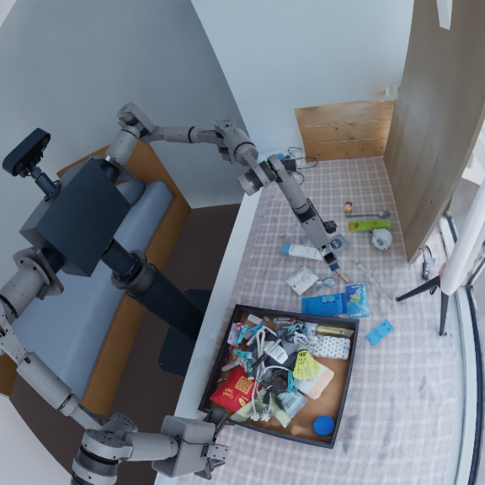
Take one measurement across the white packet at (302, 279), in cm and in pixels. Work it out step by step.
Physical span: about 7.5 cm
Opposite edges: (293, 288), (311, 271)
Span in pixels = sqrt((311 - 293)^2 + (288 - 271)^2) = 25 px
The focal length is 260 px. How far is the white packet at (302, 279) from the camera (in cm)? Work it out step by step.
Distance from the camera = focal length * physical span / span in pixels = 260 * 7.5 / 25 = 78.0 cm
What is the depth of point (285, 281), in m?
0.780
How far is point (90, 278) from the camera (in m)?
1.620
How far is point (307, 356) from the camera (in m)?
0.536
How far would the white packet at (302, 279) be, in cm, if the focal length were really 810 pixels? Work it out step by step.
Distance from the camera = focal length * physical span / span in pixels = 810 * 7.5 / 25 = 243.0 cm
